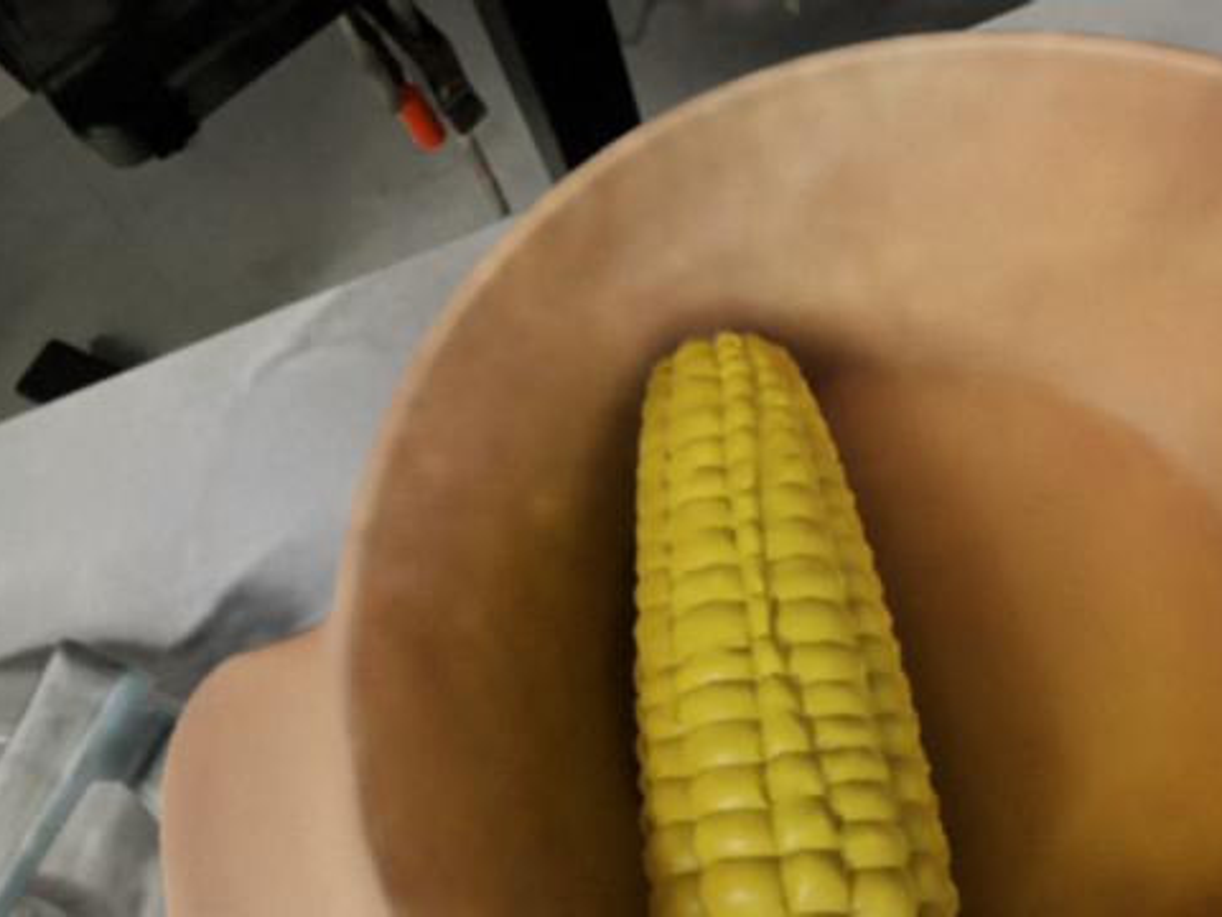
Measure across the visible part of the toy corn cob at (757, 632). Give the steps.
Real span ~ 2.8 cm
Edge pixels: (636, 646), (890, 618)
Span in pixels = sqrt((890 - 636)**2 + (646 - 618)**2) = 256 px
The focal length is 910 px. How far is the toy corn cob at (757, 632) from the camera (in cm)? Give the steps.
Depth = focal length * real span / span in pixels = 910 * 2.8 / 256 = 10.0 cm
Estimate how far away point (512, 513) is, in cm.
11.4
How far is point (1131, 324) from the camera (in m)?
0.120
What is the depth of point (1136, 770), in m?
0.109
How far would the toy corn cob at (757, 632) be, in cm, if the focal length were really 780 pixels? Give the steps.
Depth = focal length * real span / span in pixels = 780 * 2.8 / 256 = 8.5 cm
